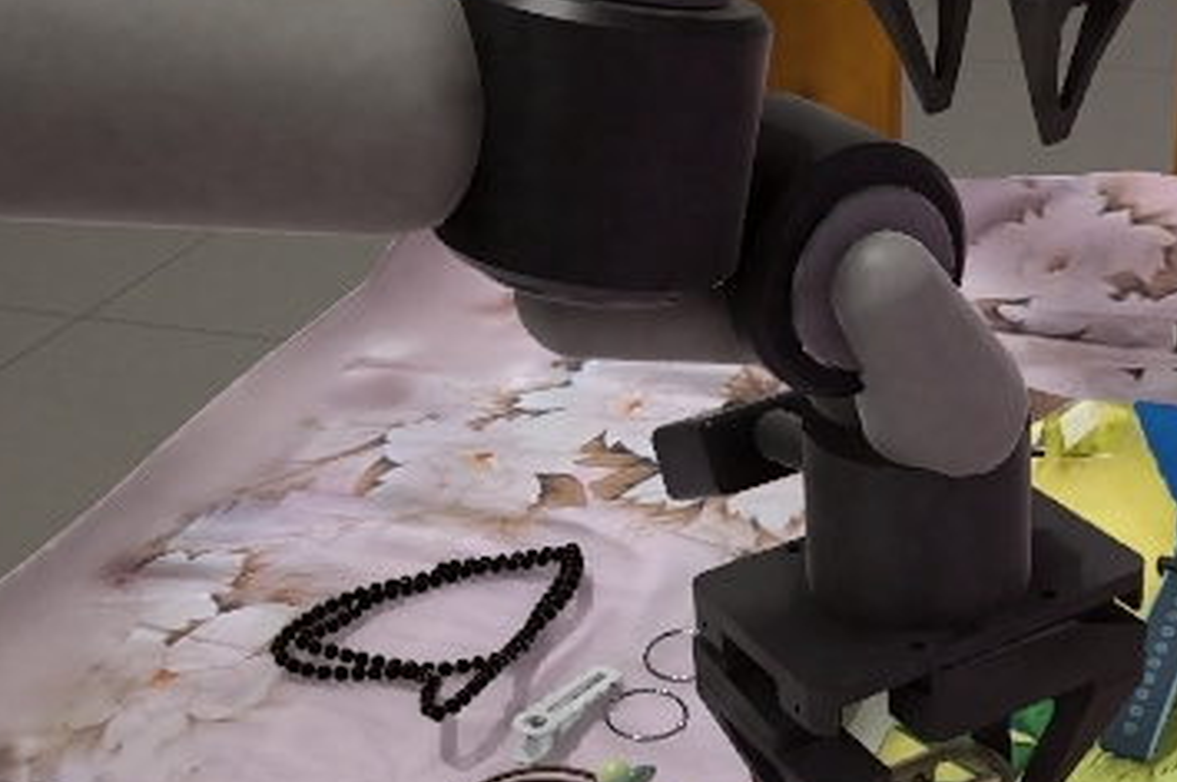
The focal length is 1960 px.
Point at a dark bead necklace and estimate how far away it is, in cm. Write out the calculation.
Pixel: (558, 591)
Opposite edges: (318, 679), (569, 602)
Size in the image = sqrt((569 - 318)^2 + (679 - 602)^2) = 263 px
True size ≈ 9.9 cm
Distance = focal length * true size / size in the image = 1960 * 9.9 / 263 = 73.8 cm
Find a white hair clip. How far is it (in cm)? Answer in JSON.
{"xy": [528, 753], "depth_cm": 69.7}
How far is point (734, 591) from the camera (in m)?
0.498
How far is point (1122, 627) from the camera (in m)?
0.507
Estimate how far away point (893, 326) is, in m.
0.410
